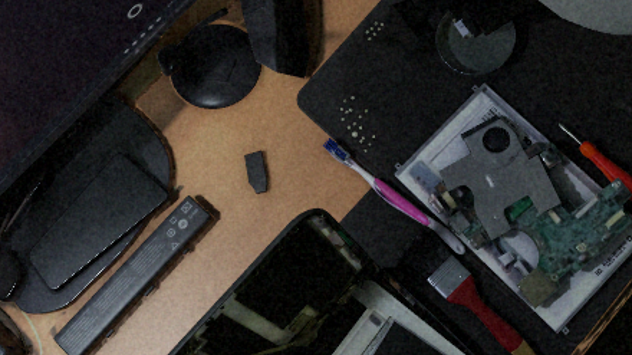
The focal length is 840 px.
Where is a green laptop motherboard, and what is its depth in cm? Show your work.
Position in the image: (565, 230)
Opposite edges: (463, 133), (593, 258)
Apparent span = √((593 - 463)² + (258 - 133)²) = 180 px
Actual span ≈ 18.7 cm
Distance = focal length · actual span / apparent span = 840 · 18.7 / 180 = 87.3 cm
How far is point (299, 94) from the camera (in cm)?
95.6
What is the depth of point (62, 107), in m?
0.85
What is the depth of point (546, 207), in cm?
86.0
